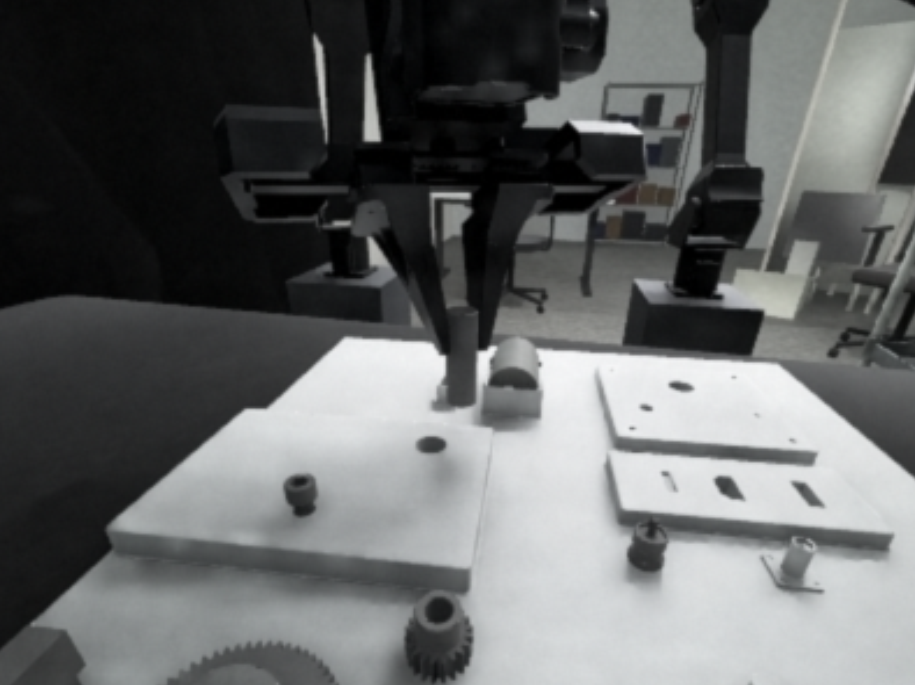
How wide do my fingers need to spread to hold the small grey gear at (430,642) in millimeters? Number only. 23
Need the closer of the grey cylinder peg at (463,372) and the grey rectangular block at (26,683) to the camera. grey rectangular block
How far off is the grey rectangular block at (26,683) from the small grey gear at (430,642) in millimeters? Number only. 108
